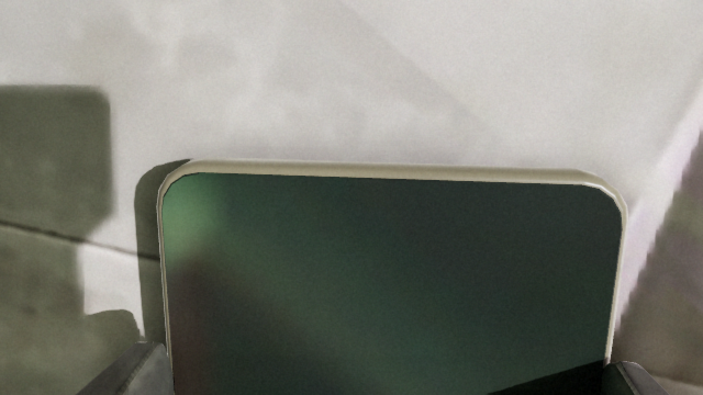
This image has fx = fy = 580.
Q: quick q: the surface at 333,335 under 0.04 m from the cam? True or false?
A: False.
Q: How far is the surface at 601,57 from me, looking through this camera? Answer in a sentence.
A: From where the picture was taken, the surface at 601,57 is about 105 mm away.
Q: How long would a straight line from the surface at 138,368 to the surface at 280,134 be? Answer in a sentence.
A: The direct distance between the surface at 138,368 and the surface at 280,134 works out to 48 mm.
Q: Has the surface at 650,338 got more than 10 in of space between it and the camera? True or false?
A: False.
